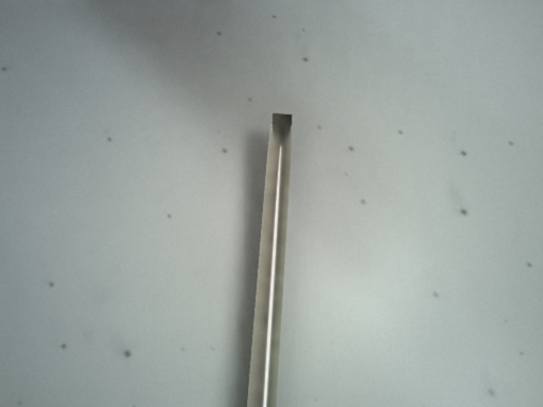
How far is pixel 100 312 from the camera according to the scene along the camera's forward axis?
0.120 metres

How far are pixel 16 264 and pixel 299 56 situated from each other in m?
0.078

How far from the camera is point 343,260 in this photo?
5.05 inches

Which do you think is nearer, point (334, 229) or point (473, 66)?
point (334, 229)

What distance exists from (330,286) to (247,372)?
0.076 feet

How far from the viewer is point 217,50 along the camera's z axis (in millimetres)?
153

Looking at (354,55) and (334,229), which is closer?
(334,229)

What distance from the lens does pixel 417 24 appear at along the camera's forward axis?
0.161m

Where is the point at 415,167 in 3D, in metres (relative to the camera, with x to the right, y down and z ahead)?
(0.031, -0.008, 0.140)

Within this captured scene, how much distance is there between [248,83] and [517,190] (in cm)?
6.4

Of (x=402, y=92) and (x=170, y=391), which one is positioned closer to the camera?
(x=170, y=391)

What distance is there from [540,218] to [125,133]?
0.090 meters

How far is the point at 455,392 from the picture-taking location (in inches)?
4.59

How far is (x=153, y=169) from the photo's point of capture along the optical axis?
136mm

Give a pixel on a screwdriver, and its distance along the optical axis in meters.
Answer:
[257, 388], 0.105 meters

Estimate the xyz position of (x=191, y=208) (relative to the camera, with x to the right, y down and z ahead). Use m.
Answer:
(-0.016, 0.001, 0.132)

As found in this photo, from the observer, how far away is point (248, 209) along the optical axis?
5.23 inches

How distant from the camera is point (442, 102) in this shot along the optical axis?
0.149 m
